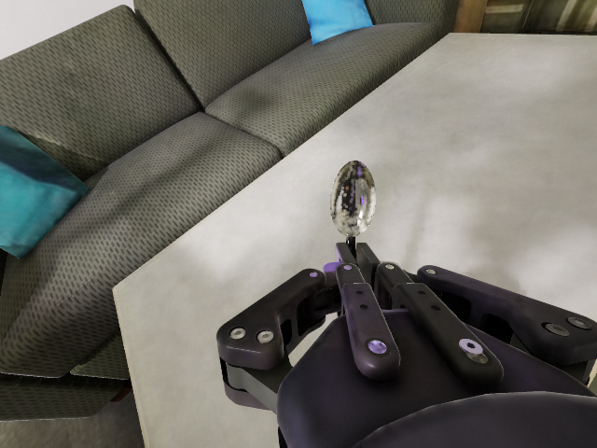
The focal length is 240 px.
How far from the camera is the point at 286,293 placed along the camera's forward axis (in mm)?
102

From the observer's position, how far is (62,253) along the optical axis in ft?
1.869

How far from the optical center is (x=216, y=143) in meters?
0.713

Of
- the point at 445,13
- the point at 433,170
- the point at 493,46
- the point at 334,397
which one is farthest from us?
the point at 445,13

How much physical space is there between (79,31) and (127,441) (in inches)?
47.93

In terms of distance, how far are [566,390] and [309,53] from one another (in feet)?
3.857

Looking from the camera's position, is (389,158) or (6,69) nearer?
(389,158)

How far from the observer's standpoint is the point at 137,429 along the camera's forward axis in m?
0.710

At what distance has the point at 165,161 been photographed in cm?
71.6

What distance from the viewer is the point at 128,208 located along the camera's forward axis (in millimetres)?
612

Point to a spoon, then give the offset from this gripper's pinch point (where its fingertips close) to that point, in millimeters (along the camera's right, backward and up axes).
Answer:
(354,215), offset (2, 3, 28)

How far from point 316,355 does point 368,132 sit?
550mm

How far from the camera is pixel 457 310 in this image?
0.114 meters

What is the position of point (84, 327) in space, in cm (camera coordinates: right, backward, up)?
(-48.5, -53.5, -23.3)

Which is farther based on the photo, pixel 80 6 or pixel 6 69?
pixel 80 6

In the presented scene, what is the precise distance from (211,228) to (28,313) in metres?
0.436

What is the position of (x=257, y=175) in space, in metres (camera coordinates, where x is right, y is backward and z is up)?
(-0.112, -0.651, 0.132)

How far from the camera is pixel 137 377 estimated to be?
0.346 m
